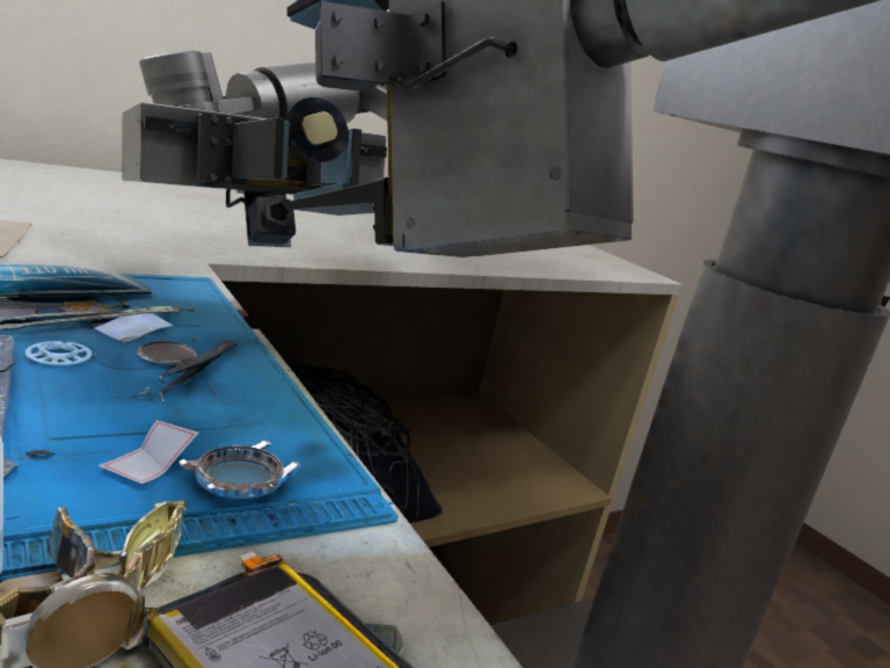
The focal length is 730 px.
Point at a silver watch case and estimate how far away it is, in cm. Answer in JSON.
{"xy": [242, 483], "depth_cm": 37.5}
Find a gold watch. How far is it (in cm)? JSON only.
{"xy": [44, 627], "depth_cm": 23.7}
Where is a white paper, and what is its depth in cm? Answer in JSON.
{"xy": [123, 327], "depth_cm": 53.3}
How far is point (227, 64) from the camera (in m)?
1.137
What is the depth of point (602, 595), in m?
0.747
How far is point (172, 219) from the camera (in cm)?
88.9
